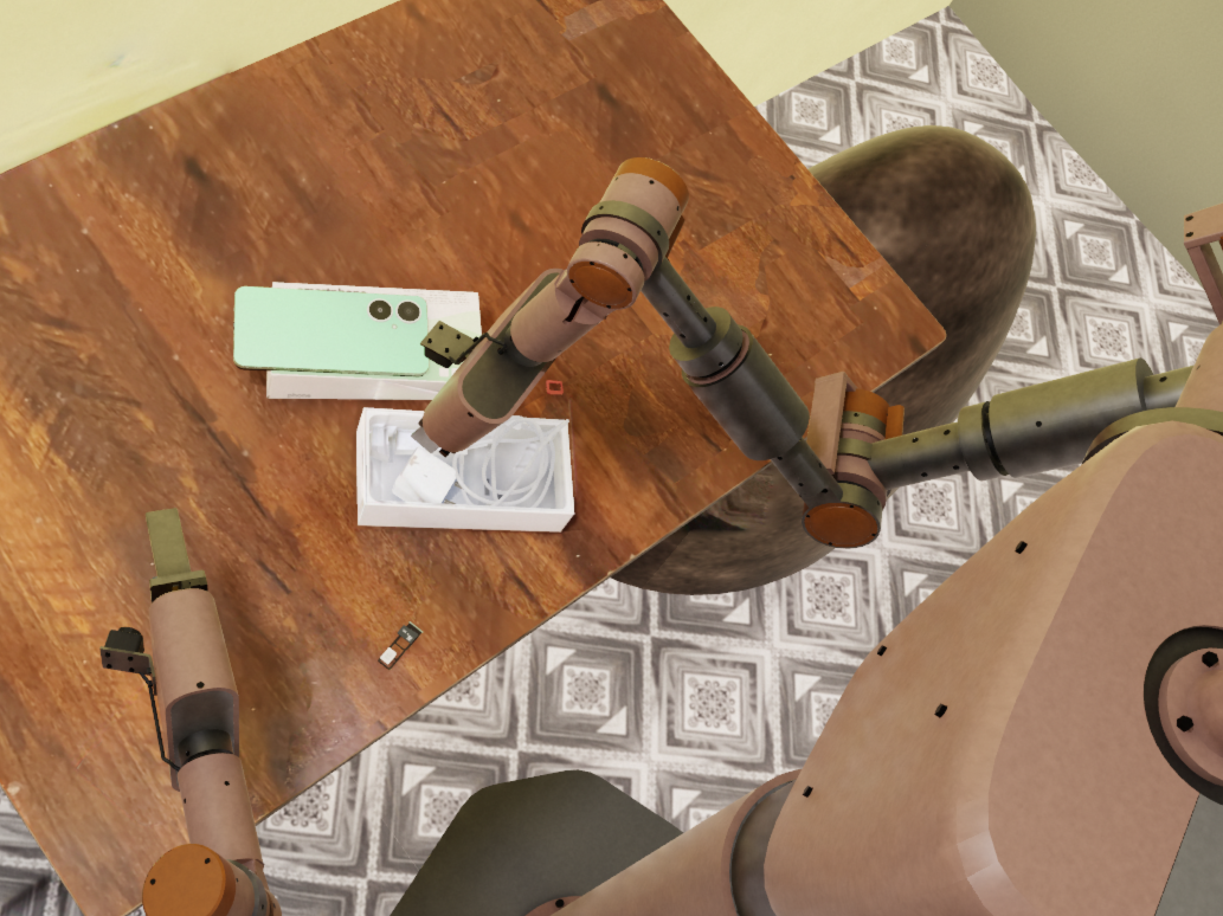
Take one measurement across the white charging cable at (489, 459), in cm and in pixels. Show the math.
Real span ≈ 9.4 cm
Edge pixels: (453, 458), (553, 463)
Span in pixels = √((553 − 453)² + (463 − 458)²) = 100 px
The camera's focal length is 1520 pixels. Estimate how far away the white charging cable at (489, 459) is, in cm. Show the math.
Depth = focal length × real span / span in pixels = 1520 × 9.4 / 100 = 142.9 cm
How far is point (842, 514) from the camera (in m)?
1.195
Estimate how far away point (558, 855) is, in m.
1.927
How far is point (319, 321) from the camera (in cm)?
132.5
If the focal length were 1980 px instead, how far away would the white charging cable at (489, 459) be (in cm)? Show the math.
Depth = focal length × real span / span in pixels = 1980 × 9.4 / 100 = 186.1 cm
